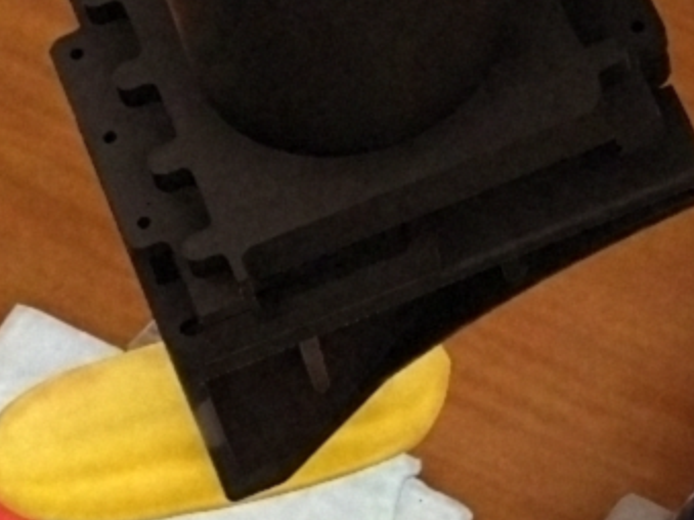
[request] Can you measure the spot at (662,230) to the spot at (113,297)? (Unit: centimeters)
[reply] roughly 12.2 centimeters
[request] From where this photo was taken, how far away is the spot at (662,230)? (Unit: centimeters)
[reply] The spot at (662,230) sits about 113.4 centimeters away.
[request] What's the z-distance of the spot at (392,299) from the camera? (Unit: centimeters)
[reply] Somewhere near 89.8 centimeters.
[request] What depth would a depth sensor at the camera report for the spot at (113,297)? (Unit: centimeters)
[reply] 111.3 centimeters, roughly.
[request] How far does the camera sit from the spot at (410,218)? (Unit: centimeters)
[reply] 88.9 centimeters from the camera.
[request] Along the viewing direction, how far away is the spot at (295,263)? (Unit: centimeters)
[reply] It's 88.8 centimeters away.
